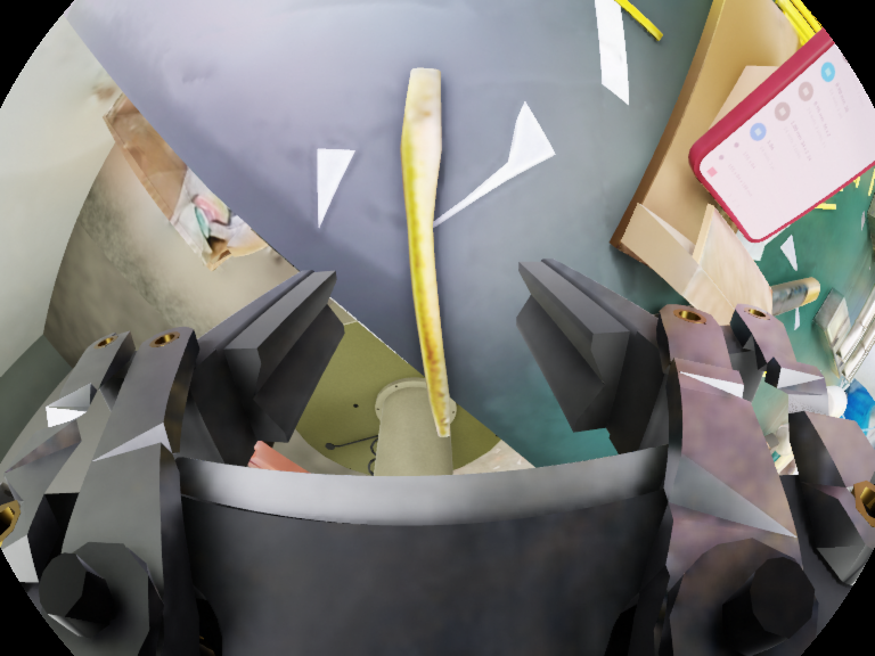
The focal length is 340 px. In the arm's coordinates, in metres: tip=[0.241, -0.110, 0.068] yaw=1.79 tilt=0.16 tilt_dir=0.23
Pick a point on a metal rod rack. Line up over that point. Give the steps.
Metal rod rack: pixel (817, 321)
Going straight down, the gripper lands at: (428, 245)
Offset right in the picture ≈ 0.383 m
Offset up in the picture ≈ -0.060 m
Picture right, in the arm's axes = (cos(yaw), sin(yaw)) = (cos(1.79), sin(1.79)) = (-0.217, 0.976)
Picture up, in the arm's axes = (-sin(yaw), cos(yaw)) = (-0.976, -0.217)
Move = offset right · picture right + offset up · picture up = 0.383 · (-0.217, 0.976) + (-0.060) · (-0.976, -0.217) = (-0.025, 0.387) m
Goal = tip + move = (0.241, -0.110) + (-0.025, 0.387) = (0.216, 0.277) m
Distance to move = √((-0.025)² + 0.387²) = 0.388 m
Lined up before the move (within 0.02 m)? 0.388 ≥ 0.02, so no
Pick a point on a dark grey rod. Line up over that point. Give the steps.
Dark grey rod: pixel (782, 296)
Going straight down, the gripper lands at: (428, 245)
Offset right in the picture ≈ 0.261 m
Offset up in the picture ≈ -0.026 m
Picture right, in the arm's axes = (cos(yaw), sin(yaw)) = (cos(1.79), sin(1.79)) = (-0.217, 0.976)
Picture up, in the arm's axes = (-sin(yaw), cos(yaw)) = (-0.976, -0.217)
Move = offset right · picture right + offset up · picture up = 0.261 · (-0.217, 0.976) + (-0.026) · (-0.976, -0.217) = (-0.031, 0.260) m
Goal = tip + move = (0.241, -0.110) + (-0.031, 0.260) = (0.210, 0.150) m
Distance to move = √((-0.031)² + 0.260²) = 0.262 m
Lined up before the move (within 0.02 m)? 0.262 ≥ 0.02, so no
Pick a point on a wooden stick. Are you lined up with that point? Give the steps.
Wooden stick: pixel (420, 105)
Going straight down, the gripper lands at: (428, 245)
Offset right in the picture ≈ 0.000 m
Offset up in the picture ≈ 0.063 m
Picture right, in the arm's axes = (cos(yaw), sin(yaw)) = (cos(1.79), sin(1.79)) = (-0.217, 0.976)
Picture up, in the arm's axes = (-sin(yaw), cos(yaw)) = (-0.976, -0.217)
Move = offset right · picture right + offset up · picture up = 0.000 · (-0.217, 0.976) + 0.063 · (-0.976, -0.217) = (-0.061, -0.014) m
Goal = tip + move = (0.241, -0.110) + (-0.061, -0.014) = (0.180, -0.124) m
Distance to move = √((-0.061)² + (-0.014)²) = 0.063 m
Lined up (within 0.02 m)? 0.063 ≥ 0.02, so no
